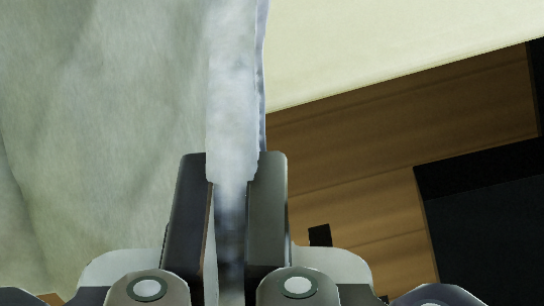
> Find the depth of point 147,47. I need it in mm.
218 millimeters
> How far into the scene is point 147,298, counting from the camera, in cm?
13.0 centimeters
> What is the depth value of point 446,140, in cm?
141.3 centimeters
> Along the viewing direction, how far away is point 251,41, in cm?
16.5 centimeters
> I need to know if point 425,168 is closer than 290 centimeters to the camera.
yes
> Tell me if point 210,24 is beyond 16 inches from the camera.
no
